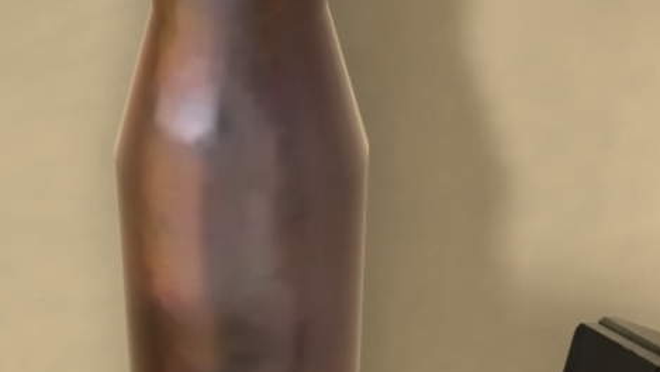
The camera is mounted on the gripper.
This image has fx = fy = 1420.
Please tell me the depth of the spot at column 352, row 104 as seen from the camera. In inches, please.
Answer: About 4.4 in.
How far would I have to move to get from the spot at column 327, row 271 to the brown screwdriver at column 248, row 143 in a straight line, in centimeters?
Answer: About 1.4 cm.
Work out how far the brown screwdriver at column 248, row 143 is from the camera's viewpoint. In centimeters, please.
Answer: About 10.5 cm.
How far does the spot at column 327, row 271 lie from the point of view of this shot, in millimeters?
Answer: About 113 mm.
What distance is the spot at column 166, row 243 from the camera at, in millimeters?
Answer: About 110 mm.
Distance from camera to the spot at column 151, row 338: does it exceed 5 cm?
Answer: Yes.
